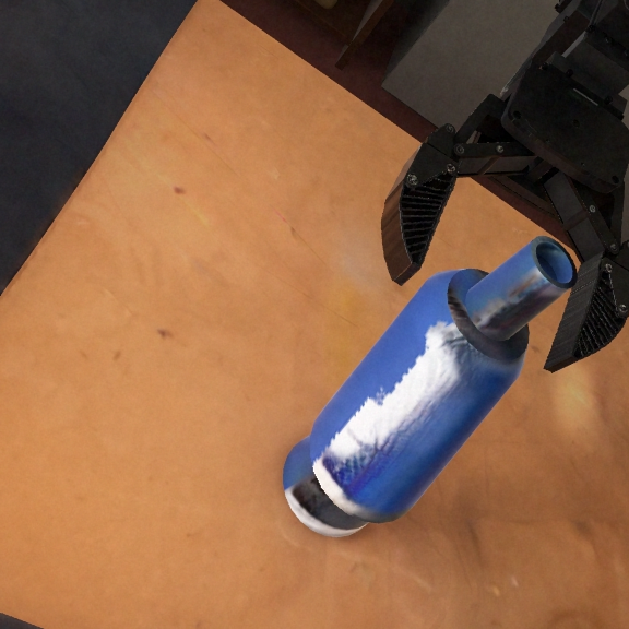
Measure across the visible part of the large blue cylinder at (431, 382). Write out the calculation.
Real size ≈ 6.8 cm
Opposite edges: (378, 340), (480, 422)
Size in the image = √((480 − 378)² + (422 − 340)²) = 131 px
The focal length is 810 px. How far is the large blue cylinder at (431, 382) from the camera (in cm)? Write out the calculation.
Depth = focal length × real size ÷ size in the image = 810 × 6.8 ÷ 131 = 42.0 cm
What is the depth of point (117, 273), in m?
0.51
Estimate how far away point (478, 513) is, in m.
0.58
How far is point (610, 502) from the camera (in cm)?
67.3
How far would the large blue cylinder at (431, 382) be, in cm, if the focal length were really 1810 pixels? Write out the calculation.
Depth = focal length × real size ÷ size in the image = 1810 × 6.8 ÷ 131 = 94.0 cm
